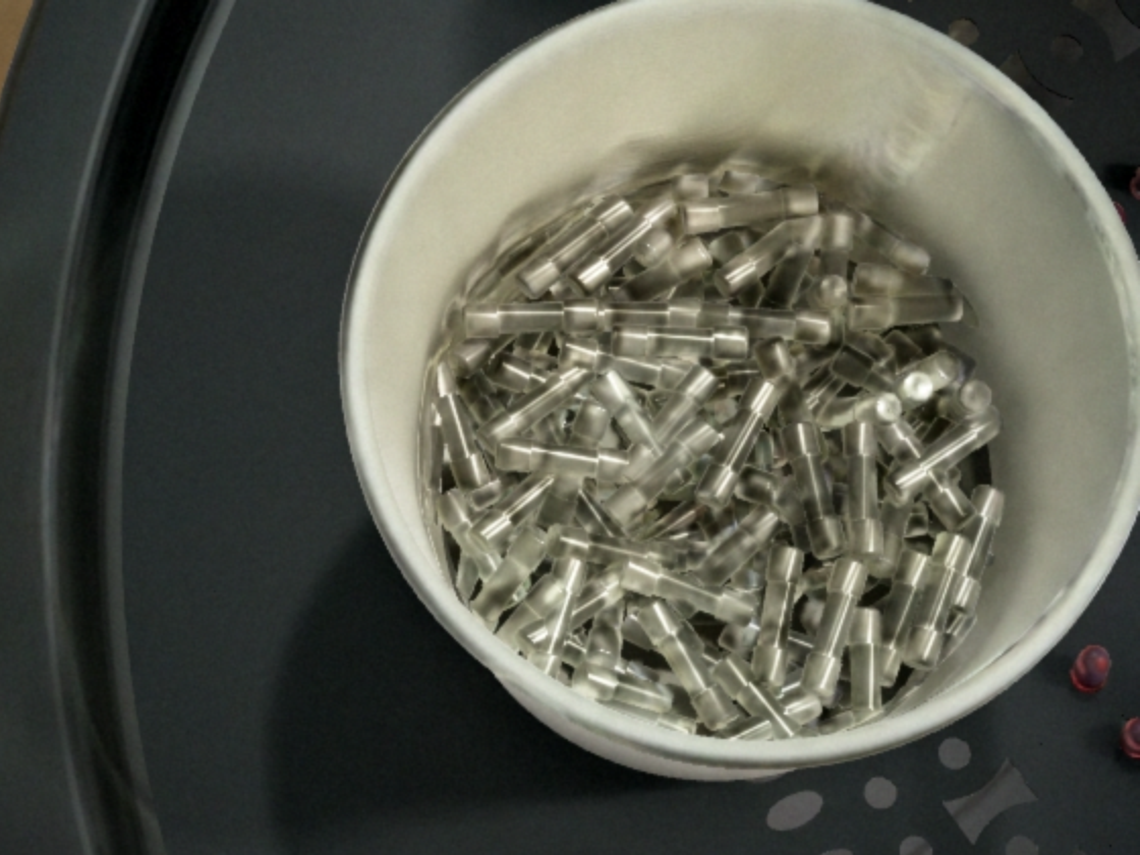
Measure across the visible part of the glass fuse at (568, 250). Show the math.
Real size ≈ 2.0 cm
Edge pixels: (521, 290), (626, 202)
Apparent size = √((626 - 521)² + (290 - 202)²) = 137 px
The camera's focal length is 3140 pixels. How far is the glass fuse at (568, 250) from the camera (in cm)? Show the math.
Distance = focal length × real size / apparent size = 3140 × 2.0 / 137 = 45.8 cm
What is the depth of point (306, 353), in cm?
50.9
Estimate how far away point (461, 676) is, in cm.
49.5
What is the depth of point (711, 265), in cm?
47.7
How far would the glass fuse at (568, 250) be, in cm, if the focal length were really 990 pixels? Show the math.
Distance = focal length × real size / apparent size = 990 × 2.0 / 137 = 14.5 cm
